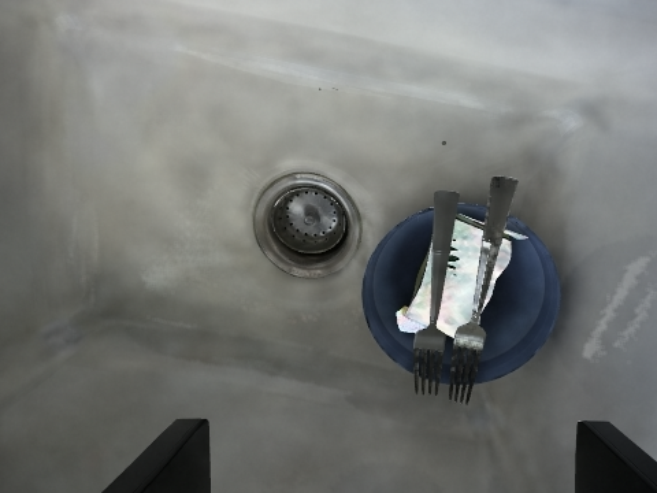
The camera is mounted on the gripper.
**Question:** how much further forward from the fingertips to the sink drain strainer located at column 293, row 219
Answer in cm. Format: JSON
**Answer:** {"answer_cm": 36}

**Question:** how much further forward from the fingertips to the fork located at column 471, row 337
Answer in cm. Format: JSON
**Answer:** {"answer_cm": 27}

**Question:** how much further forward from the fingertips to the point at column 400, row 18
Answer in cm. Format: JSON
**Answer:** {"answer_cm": 16}

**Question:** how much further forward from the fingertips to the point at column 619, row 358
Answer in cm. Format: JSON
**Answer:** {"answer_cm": 18}

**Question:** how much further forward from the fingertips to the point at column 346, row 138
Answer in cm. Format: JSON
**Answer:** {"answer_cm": 30}

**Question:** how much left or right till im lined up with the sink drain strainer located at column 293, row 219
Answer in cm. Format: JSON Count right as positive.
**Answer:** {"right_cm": -9}

